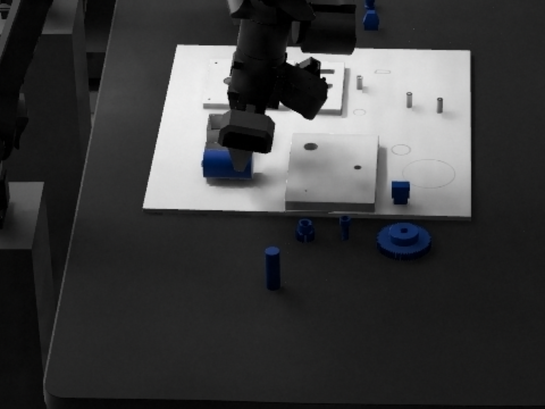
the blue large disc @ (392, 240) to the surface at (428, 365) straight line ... 0.7 feet
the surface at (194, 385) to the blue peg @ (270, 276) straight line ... 0.6 feet
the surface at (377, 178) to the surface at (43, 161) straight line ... 2.0 feet
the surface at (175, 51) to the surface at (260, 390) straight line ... 2.4 feet
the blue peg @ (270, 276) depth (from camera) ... 8.2 feet
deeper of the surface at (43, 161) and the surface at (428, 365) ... the surface at (43, 161)
